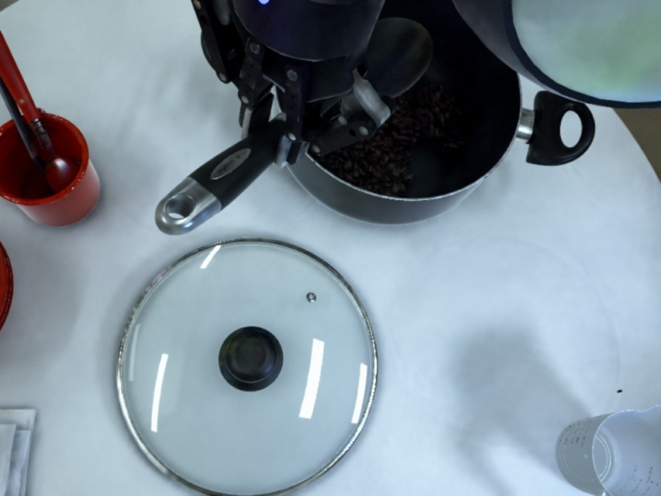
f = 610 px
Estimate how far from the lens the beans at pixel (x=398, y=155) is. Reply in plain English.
67.0 cm.

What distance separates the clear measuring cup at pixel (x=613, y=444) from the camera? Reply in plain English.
It's about 61.9 cm away.

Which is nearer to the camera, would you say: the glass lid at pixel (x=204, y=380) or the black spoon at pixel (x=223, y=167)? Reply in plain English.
Looks like the black spoon.

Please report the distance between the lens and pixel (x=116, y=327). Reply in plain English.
58.9 cm from the camera.

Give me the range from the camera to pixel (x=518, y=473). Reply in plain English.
60.1 cm from the camera.

